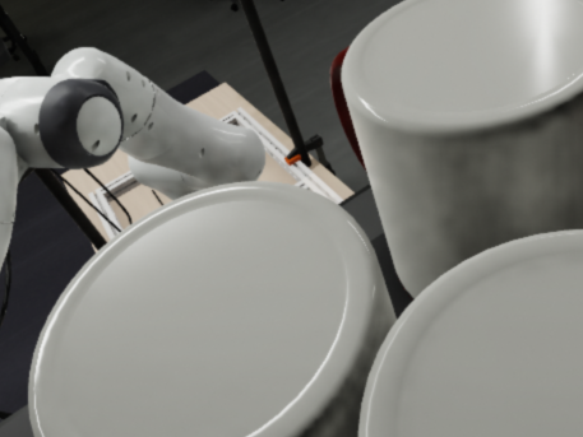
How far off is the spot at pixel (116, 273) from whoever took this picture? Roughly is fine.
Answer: 15cm
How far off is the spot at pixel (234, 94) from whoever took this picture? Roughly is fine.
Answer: 190cm
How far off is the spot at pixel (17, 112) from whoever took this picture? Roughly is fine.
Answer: 66cm
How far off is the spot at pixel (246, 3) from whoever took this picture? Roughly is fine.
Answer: 122cm
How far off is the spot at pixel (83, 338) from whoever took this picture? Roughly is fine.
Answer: 13cm
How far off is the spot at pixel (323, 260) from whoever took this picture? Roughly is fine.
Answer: 13cm
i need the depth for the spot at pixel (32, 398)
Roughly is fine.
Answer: 13cm
